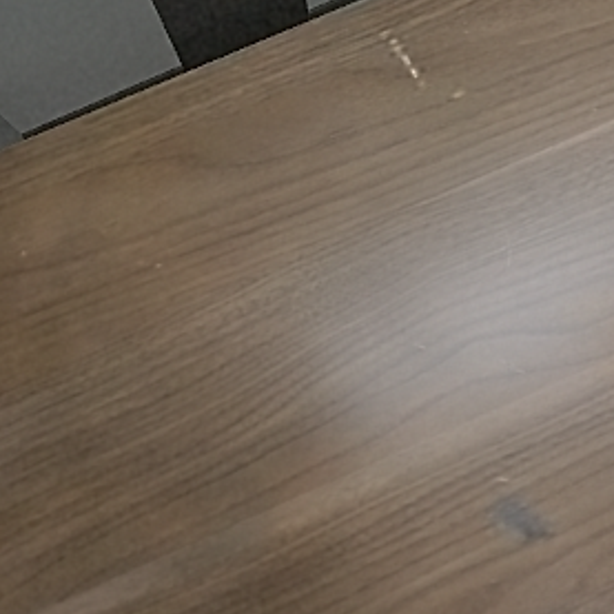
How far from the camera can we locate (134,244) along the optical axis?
0.240 m

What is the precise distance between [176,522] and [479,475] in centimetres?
14.3

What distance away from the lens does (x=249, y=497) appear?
188mm

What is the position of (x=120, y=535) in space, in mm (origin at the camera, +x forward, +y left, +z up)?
(190, 86, -109)

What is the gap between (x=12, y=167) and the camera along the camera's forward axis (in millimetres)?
262

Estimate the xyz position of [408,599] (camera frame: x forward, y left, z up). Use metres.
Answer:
(0.161, -0.046, -0.134)

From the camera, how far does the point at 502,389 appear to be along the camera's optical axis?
0.625 ft

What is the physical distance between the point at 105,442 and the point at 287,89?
0.632 feet

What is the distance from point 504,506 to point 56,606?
0.695 ft

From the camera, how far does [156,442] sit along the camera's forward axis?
0.204m

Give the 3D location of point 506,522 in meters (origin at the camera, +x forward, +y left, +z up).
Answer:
(0.168, -0.092, -0.100)

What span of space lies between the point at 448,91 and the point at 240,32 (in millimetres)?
360

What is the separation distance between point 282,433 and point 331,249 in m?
0.092

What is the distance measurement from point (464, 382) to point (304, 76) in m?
0.170

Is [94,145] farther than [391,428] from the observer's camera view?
Yes

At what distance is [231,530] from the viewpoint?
7.24 inches

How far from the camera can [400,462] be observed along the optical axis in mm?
185

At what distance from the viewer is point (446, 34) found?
0.846 feet

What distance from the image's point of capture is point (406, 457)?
185 mm
